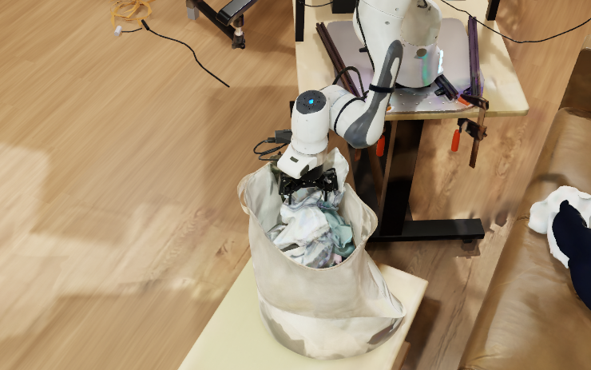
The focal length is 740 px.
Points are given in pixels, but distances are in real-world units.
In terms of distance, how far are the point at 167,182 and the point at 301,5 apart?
39.66 inches

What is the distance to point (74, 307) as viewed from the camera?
256.9cm

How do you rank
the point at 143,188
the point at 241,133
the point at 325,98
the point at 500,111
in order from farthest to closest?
1. the point at 241,133
2. the point at 143,188
3. the point at 500,111
4. the point at 325,98

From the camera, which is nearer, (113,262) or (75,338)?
(75,338)

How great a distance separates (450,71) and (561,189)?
0.502 metres

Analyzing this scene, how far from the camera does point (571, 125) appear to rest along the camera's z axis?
257.1 cm

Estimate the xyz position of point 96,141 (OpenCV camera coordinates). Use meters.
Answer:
(-0.838, -0.181, 3.120)

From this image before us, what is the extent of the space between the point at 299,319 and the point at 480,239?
1.200 metres

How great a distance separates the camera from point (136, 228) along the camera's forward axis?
2.808 metres

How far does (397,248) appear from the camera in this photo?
109.10 inches

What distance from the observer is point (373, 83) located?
1.665m

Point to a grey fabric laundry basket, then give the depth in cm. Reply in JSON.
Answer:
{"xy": [300, 301], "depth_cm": 175.7}

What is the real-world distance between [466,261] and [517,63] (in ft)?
4.093

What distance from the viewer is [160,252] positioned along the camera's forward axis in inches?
107.65

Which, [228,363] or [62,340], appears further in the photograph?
[62,340]

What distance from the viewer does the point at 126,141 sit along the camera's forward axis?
3.124 meters

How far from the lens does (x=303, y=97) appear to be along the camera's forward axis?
168.0 centimetres

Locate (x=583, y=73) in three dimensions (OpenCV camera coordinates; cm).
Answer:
(99.1, -38.2, 256.0)
